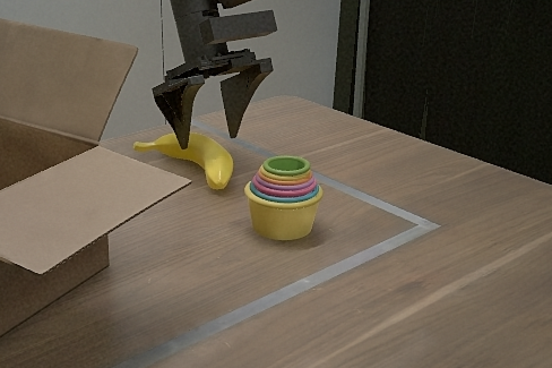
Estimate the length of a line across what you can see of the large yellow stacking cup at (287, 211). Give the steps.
Physical span ≈ 7.1 cm
Edges: (250, 209), (315, 214)
Span in pixels = √((315 − 250)² + (214 − 209)²) = 65 px
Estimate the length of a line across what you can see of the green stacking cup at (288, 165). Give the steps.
Physical span ≈ 5.2 cm
Edges: (262, 165), (310, 165)
Span in pixels = 310 − 262 = 48 px
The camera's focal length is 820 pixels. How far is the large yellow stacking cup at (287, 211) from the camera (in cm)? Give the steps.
Depth = focal length × physical span / span in pixels = 820 × 7.1 / 65 = 89.6 cm
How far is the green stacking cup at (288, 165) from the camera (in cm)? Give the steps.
Depth = focal length × physical span / span in pixels = 820 × 5.2 / 48 = 88.8 cm
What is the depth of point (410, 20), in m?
2.49
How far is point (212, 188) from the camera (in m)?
1.02
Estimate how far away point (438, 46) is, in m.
2.45
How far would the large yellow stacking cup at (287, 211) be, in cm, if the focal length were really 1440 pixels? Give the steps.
Depth = focal length × physical span / span in pixels = 1440 × 7.1 / 65 = 157.3 cm
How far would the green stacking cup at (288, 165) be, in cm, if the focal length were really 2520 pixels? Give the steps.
Depth = focal length × physical span / span in pixels = 2520 × 5.2 / 48 = 273.0 cm
